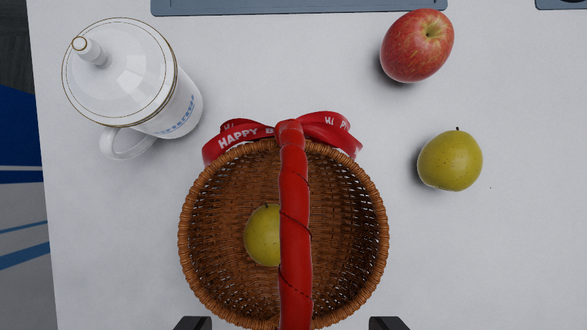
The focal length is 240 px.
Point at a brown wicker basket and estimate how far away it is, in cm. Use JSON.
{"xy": [311, 180], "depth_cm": 27.1}
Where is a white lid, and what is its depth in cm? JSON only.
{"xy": [94, 81], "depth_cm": 17.6}
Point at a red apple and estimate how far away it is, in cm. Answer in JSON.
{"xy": [422, 58], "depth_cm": 23.6}
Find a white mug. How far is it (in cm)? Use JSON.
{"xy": [181, 109], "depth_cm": 23.0}
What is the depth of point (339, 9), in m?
0.30
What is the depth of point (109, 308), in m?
0.28
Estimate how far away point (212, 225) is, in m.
0.26
